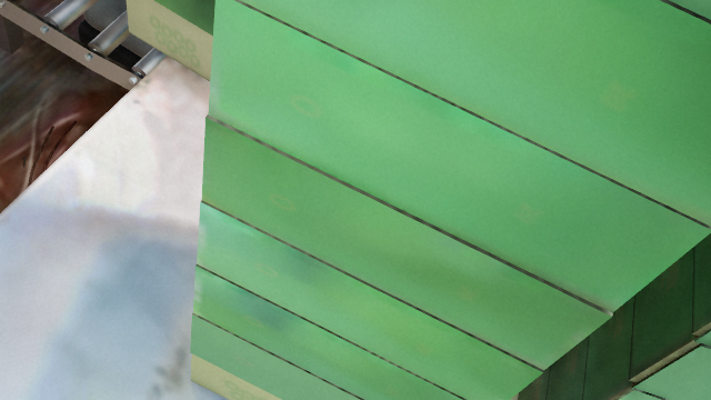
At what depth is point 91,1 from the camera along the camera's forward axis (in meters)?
1.075

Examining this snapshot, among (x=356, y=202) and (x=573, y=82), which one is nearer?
(x=573, y=82)

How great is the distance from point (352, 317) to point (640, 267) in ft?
0.705

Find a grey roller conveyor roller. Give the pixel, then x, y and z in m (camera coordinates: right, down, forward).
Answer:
(64,9), at (-0.384, -0.252, 1.045)

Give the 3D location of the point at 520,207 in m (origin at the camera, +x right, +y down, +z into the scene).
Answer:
(0.078, 0.003, 0.372)

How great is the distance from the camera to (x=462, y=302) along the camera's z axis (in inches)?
18.04

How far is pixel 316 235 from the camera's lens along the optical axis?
468mm

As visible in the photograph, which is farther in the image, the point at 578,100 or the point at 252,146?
the point at 252,146

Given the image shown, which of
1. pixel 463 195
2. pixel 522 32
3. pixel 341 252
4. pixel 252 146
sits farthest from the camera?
pixel 341 252

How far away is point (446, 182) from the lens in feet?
1.252

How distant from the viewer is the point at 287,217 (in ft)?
1.529

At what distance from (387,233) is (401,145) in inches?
2.96

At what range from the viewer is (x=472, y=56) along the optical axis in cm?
31.4

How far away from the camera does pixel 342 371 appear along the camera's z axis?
0.607 meters

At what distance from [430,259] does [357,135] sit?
0.093 meters

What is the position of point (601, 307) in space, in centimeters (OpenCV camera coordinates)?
(12.7, 5.5, 40.8)

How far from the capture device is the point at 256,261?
52.6 cm

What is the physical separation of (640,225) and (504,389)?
208 mm

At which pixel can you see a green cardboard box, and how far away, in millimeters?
[493, 377], 512 millimeters
